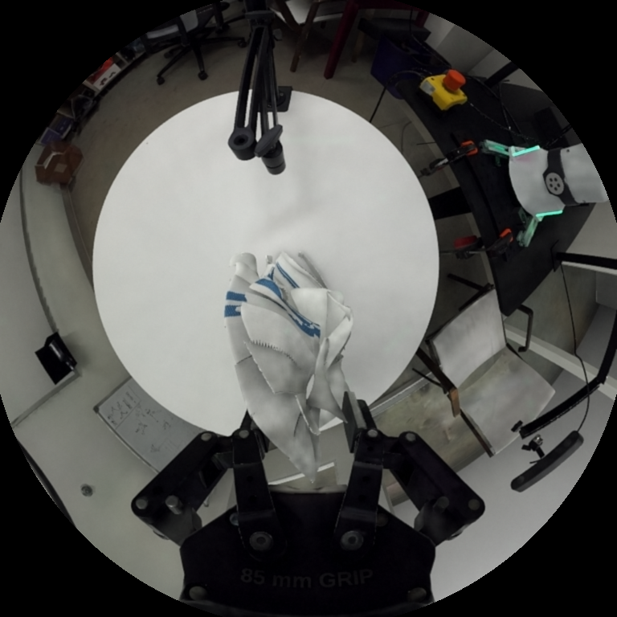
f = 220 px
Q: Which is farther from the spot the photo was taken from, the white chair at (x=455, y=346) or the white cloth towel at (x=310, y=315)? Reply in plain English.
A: Between the white chair at (x=455, y=346) and the white cloth towel at (x=310, y=315), the one lying at greater depth is the white chair.
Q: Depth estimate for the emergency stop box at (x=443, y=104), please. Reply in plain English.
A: The distance between the camera and the emergency stop box at (x=443, y=104) comes out to 0.236 m.
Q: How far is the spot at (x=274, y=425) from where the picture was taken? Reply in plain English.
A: Along the camera's viewing axis, the spot at (x=274, y=425) is 0.101 m out.
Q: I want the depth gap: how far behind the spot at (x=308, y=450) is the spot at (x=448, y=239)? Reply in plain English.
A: The depth gap between the spot at (x=308, y=450) and the farther spot at (x=448, y=239) is 1.001 m.
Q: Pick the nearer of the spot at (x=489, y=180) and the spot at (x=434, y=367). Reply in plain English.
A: Looking at the spot at (x=489, y=180) and the spot at (x=434, y=367), what sits nearer the lens is the spot at (x=489, y=180).
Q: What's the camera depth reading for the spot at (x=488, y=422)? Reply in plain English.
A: The depth of the spot at (x=488, y=422) is 0.636 m.
